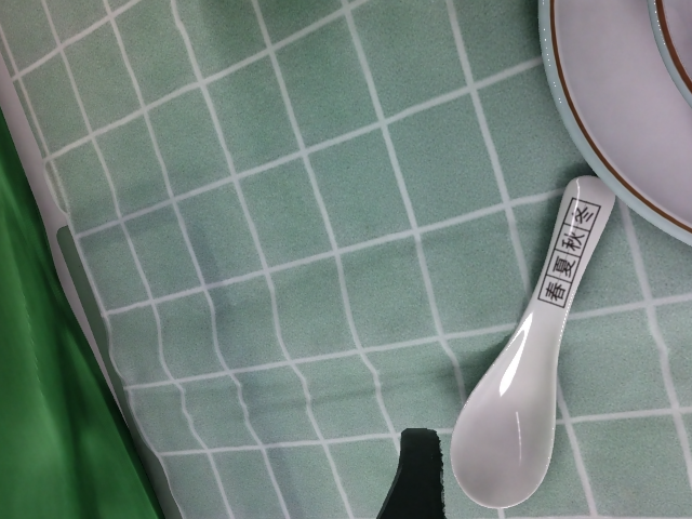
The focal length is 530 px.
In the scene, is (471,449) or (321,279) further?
(321,279)

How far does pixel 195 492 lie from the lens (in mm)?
314

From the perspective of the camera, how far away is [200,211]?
262 mm

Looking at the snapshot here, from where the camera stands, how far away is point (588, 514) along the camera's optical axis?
0.223 m

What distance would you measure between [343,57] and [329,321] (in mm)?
116

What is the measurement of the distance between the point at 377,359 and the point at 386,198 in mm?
73

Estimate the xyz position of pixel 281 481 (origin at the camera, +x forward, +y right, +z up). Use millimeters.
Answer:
(284, -35, -120)

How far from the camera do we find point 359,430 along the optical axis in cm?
25.7

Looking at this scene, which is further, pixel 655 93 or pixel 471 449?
pixel 471 449

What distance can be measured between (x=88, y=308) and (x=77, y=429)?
0.070 metres

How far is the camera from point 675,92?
17.0 centimetres

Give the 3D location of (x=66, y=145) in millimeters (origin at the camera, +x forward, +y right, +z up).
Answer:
(290, -154, 63)

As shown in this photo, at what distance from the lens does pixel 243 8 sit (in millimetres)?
229

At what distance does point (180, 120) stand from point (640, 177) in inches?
7.88

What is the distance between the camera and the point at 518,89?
19.4cm

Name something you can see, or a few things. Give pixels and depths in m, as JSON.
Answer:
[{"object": "white spoon", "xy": [503, 423], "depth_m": 0.221}]

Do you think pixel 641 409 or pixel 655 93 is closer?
pixel 655 93

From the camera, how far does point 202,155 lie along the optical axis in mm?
255
